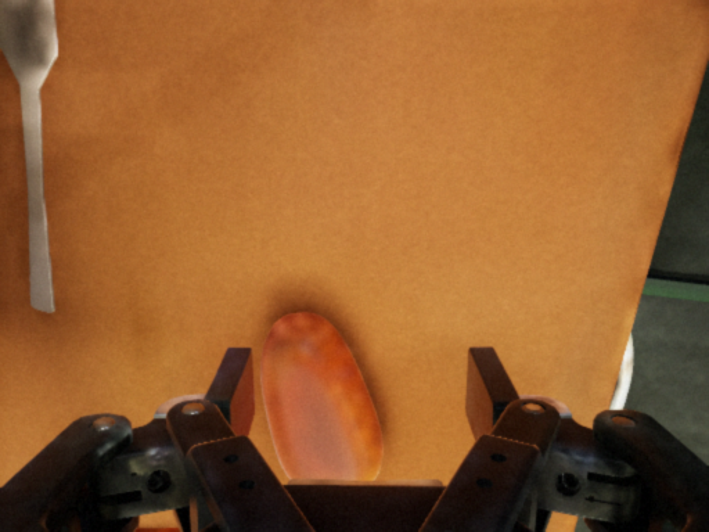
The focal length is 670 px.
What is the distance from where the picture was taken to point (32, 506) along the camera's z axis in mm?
118

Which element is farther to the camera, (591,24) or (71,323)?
(71,323)

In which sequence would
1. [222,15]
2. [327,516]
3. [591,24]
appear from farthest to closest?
[222,15] → [591,24] → [327,516]

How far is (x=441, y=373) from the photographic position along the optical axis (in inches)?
11.16

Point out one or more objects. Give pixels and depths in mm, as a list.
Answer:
- utensil [18, 18]: 245 mm

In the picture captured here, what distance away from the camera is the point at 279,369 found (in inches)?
10.61

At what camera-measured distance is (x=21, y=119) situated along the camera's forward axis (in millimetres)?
266

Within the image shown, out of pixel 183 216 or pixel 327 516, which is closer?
pixel 327 516

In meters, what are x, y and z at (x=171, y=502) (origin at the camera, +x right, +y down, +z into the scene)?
(-0.041, 0.053, 0.150)

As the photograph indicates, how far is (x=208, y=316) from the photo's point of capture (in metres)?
0.293

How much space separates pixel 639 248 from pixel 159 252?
0.188 metres

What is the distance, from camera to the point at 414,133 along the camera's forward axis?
0.784 ft

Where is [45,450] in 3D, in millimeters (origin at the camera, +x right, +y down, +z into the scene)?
(-62, 37, 136)

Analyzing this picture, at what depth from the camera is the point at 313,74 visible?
0.236 metres

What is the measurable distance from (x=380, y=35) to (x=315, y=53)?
2.4 centimetres

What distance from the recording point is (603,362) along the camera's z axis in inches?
10.50

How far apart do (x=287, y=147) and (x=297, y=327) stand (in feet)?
0.235

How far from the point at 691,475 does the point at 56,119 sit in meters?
0.245
